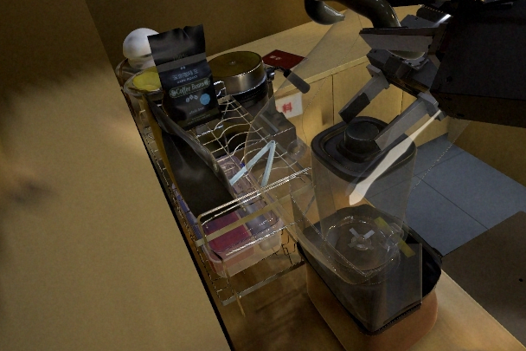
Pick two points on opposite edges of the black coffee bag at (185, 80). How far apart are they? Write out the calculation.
True span ≈ 21.8 cm
Endpoints: (174, 28), (195, 126)
Apparent span = √((195 - 174)² + (126 - 28)²) = 100 px
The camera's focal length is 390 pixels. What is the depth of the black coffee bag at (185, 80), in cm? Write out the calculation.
Depth = focal length · true span / apparent span = 390 · 21.8 / 100 = 85.0 cm
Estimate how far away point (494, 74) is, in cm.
24.0
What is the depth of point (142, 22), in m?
1.706
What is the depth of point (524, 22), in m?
0.239
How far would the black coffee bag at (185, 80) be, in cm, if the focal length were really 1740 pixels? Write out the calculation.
Depth = focal length · true span / apparent span = 1740 · 21.8 / 100 = 379.3 cm
